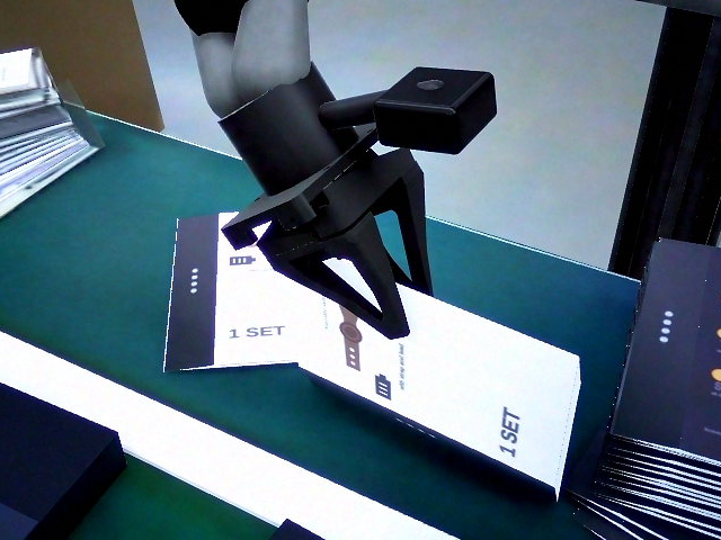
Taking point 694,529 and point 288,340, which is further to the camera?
point 288,340

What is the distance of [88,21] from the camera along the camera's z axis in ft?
4.163

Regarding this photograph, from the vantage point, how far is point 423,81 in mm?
402

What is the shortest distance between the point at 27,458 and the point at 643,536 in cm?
35.2

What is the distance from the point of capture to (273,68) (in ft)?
1.390

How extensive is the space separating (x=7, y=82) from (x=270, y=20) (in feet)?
1.676

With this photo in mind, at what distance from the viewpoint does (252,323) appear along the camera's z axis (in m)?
0.639

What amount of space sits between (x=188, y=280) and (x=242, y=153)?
249 mm

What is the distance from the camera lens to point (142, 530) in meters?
0.518

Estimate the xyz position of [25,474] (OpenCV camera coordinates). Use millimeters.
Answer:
(-191, 117, 509)

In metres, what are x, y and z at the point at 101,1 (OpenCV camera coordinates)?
(-0.371, -0.386, 1.285)

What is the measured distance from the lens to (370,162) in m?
0.451

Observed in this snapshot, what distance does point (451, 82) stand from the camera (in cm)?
39.6

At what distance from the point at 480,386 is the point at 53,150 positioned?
0.504 m

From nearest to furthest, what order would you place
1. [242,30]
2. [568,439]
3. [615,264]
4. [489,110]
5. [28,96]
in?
[489,110], [242,30], [568,439], [28,96], [615,264]

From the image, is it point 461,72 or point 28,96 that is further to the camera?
point 28,96

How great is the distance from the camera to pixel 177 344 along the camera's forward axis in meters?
0.626

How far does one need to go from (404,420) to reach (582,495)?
0.111m

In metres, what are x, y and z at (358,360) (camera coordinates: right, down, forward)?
(-0.001, 0.053, 0.527)

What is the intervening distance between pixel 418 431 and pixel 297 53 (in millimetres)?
247

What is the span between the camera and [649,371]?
50.4cm

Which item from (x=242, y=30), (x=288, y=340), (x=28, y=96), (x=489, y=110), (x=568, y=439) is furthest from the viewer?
(x=28, y=96)
